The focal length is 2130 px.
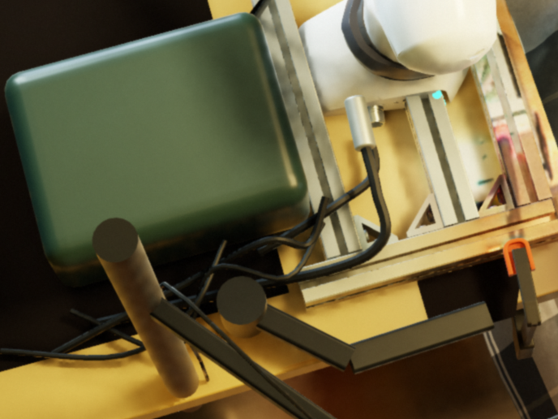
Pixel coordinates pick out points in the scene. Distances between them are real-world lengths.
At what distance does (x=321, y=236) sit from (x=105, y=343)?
0.815 feet

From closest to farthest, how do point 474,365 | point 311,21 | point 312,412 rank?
point 312,412
point 311,21
point 474,365

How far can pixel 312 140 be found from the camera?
87.13 inches

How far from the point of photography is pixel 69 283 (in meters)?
2.18

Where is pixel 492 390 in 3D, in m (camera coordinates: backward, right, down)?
(-2.980, 0.300, 0.254)

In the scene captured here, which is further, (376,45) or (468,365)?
(468,365)

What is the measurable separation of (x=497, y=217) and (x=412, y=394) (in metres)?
0.85

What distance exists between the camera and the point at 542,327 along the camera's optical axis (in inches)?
96.16

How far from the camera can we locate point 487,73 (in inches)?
87.06

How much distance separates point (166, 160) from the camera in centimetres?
211.0

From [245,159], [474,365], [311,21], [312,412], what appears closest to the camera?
[312,412]

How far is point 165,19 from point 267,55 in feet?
0.60

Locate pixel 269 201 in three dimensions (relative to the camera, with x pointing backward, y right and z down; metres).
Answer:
(-2.101, -0.009, -0.008)

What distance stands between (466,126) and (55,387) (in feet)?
1.67

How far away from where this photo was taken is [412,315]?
2.19 metres

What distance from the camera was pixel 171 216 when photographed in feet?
6.88

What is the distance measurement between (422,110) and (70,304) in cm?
41.6

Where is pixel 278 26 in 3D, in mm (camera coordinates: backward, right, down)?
(-2247, 0, -193)

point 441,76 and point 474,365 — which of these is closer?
point 441,76

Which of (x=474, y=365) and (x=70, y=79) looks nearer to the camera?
(x=70, y=79)

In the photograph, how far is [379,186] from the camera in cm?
213.9

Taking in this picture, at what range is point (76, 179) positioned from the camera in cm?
210.9

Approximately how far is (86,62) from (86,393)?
0.34 m
